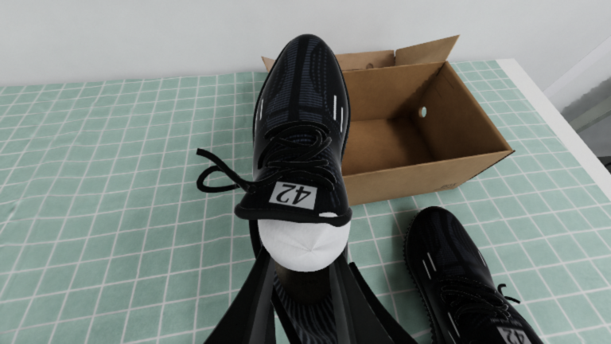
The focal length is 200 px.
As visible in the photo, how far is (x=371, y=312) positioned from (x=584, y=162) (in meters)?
0.660

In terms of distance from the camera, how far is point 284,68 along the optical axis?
0.600ft

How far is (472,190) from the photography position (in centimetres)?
39.0

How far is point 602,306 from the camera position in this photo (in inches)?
11.71

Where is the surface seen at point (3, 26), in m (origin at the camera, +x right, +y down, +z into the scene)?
(-0.658, -0.316, 0.441)

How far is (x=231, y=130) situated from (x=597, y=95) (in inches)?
55.92

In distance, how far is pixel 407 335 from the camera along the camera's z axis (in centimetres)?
12.8

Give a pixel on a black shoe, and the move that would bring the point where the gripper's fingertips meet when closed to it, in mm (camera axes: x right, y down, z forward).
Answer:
[317, 130], offset (10, -77, 24)

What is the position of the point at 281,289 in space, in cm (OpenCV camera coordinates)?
(-2.2, 10.6, 18.3)

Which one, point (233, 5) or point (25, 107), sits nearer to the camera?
point (233, 5)

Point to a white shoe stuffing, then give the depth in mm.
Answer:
(297, 251), 90 mm

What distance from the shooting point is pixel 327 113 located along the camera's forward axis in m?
0.171

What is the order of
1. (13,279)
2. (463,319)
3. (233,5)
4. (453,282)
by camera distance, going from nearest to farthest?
(463,319)
(453,282)
(13,279)
(233,5)

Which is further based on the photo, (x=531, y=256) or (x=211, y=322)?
(x=531, y=256)

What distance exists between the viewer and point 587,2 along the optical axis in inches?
20.42

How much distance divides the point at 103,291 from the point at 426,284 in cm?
47.0

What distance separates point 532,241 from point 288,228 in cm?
47.1

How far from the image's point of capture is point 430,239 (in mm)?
296

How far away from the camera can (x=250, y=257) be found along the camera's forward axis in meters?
0.327
